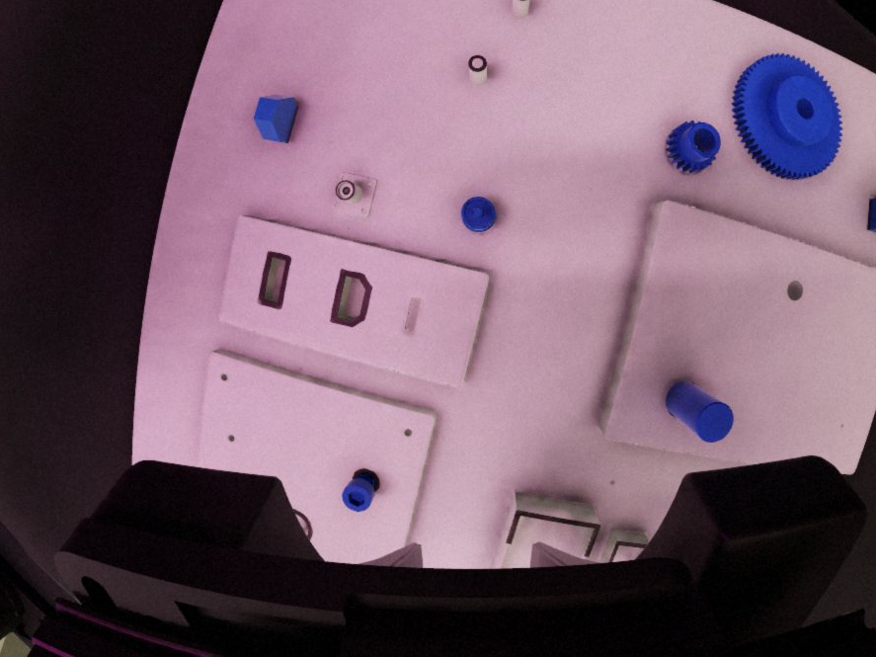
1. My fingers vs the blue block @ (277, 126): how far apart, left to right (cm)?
8.6 cm to the left
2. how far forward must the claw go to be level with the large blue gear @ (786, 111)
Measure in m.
0.105 m
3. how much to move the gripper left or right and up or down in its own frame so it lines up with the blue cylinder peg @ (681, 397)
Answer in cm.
8.3 cm to the right, 1.7 cm up
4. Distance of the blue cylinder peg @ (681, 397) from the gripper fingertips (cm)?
10.4 cm
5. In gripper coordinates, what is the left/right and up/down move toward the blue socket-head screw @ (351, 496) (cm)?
5.3 cm to the left, 3.0 cm down
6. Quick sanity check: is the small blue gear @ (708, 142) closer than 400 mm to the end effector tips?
yes
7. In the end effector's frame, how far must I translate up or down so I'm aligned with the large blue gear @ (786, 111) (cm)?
13.3 cm up
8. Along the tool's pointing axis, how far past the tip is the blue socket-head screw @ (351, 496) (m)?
0.055 m
